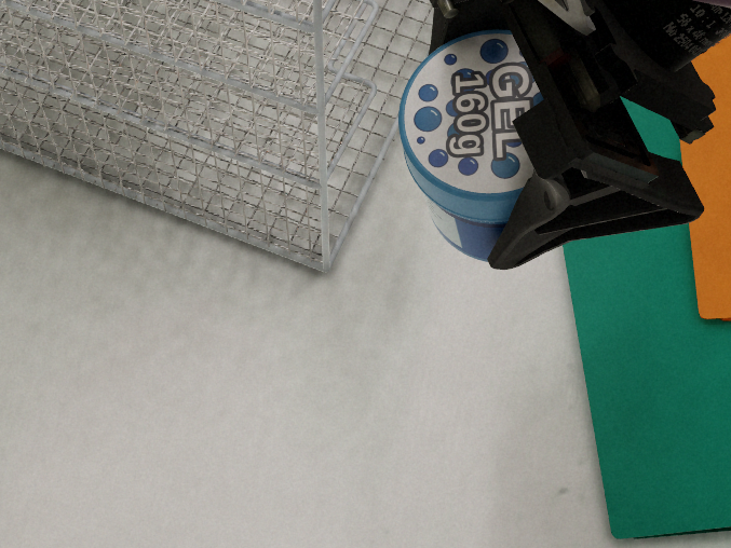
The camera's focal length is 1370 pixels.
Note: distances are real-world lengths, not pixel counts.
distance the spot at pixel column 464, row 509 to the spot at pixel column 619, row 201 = 26.6 centimetres
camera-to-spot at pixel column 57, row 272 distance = 75.2 centimetres
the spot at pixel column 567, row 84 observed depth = 41.2 centimetres
